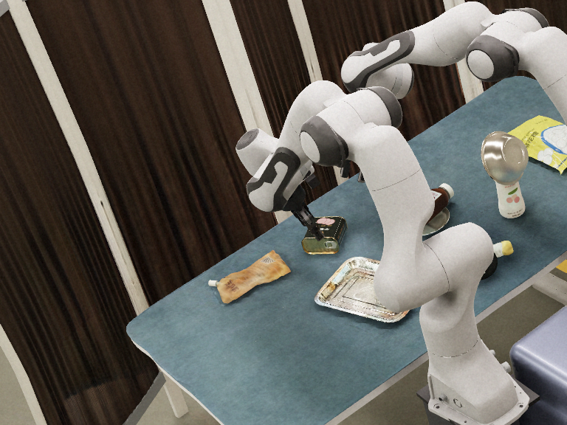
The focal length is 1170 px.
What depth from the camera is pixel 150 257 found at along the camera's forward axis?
3424 mm

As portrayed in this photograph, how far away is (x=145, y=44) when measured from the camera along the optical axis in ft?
10.064

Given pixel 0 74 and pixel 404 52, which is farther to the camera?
pixel 0 74

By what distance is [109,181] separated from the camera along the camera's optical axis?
3.262 m

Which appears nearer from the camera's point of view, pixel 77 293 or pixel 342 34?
pixel 77 293

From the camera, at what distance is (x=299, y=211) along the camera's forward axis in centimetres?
284.0

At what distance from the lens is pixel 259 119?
323.7 cm

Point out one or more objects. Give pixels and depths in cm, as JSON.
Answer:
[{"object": "orange spout pouch", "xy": [261, 271], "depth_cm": 301.0}, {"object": "white bottle", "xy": [510, 208], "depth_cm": 291.1}, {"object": "silver bowl", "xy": [500, 164], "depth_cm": 281.4}]

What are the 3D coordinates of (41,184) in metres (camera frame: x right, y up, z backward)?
(-0.632, 0.072, -3.061)

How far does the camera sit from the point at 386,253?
2.284 meters

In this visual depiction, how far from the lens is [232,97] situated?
3.192 metres

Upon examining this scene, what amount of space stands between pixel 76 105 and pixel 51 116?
0.251 ft

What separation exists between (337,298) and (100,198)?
80.3cm

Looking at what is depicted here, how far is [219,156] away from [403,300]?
115.0cm

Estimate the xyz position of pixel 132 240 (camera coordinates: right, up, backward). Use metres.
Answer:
(-0.435, -0.080, -3.380)

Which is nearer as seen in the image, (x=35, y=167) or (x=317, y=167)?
(x=35, y=167)

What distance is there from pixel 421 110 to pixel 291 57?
0.480m

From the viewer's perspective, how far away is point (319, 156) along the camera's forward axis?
7.520 feet
